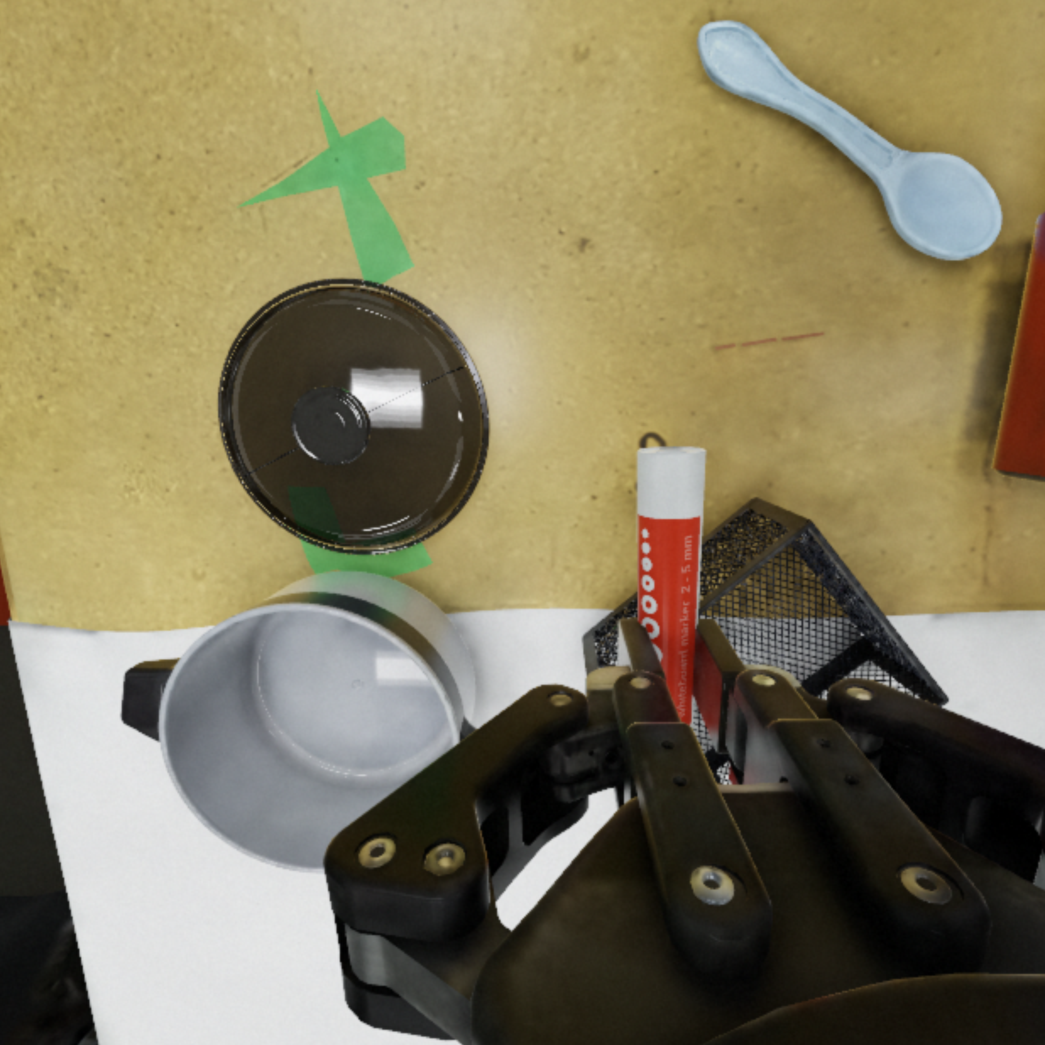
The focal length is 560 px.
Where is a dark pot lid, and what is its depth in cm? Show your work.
Pixel: (339, 382)
Edges: (252, 316), (454, 518)
Span in the image = √((454 - 252)² + (518 - 316)²) = 286 px
Physical span ≈ 12.0 cm
Distance = focal length · physical span / span in the image = 560 · 12.0 / 286 = 23.5 cm
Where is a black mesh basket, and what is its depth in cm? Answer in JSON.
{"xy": [861, 614], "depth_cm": 24.7}
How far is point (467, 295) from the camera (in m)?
0.25
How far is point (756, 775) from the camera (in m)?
0.11
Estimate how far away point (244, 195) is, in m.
0.24
